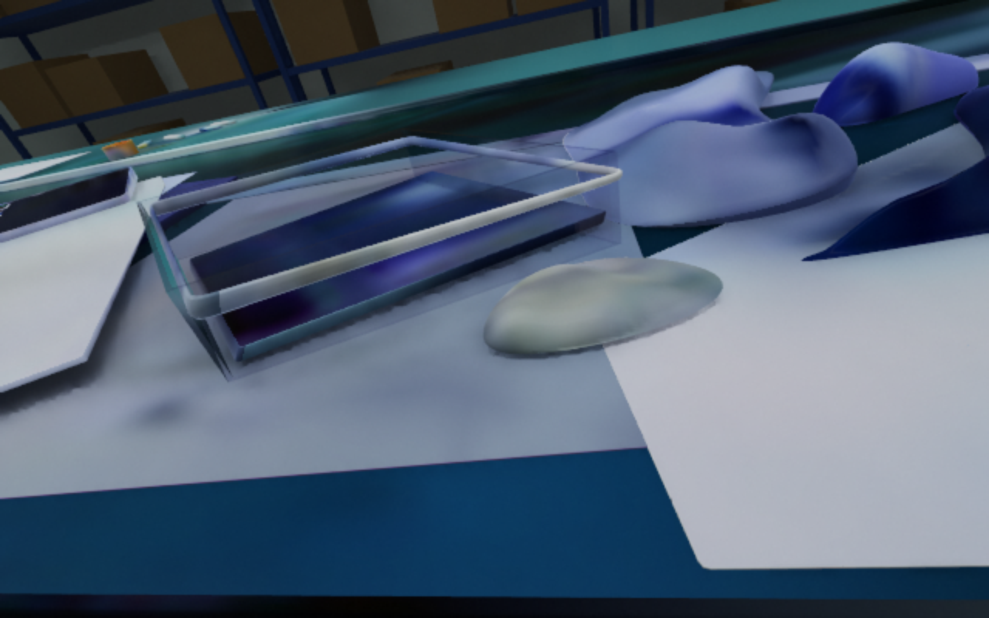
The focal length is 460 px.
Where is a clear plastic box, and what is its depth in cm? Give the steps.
Location: (550, 190)
Edges: (169, 296), (609, 149)
Size in the image = sqrt((609 - 169)**2 + (296 - 149)**2) = 464 px
Actual size ~ 19.6 cm
Distance = focal length * actual size / size in the image = 460 * 19.6 / 464 = 19.4 cm
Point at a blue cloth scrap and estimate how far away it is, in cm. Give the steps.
Location: (915, 71)
Edges: (880, 44), (901, 112)
Size in the image = sqrt((901 - 880)**2 + (112 - 44)**2) = 71 px
Actual size ~ 4.8 cm
Distance = focal length * actual size / size in the image = 460 * 4.8 / 71 = 31.1 cm
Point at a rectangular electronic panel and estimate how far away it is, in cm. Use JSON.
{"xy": [118, 186], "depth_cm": 54.2}
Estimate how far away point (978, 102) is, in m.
0.275
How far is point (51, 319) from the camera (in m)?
0.271
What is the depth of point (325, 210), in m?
0.359
